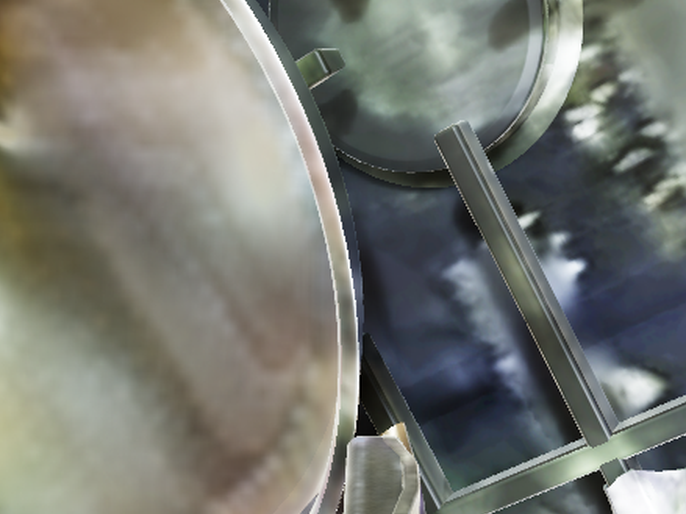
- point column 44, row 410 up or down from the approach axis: down
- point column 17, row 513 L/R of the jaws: left
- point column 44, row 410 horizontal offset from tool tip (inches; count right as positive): -5.7
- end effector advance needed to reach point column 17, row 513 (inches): 8.7
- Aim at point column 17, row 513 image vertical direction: down
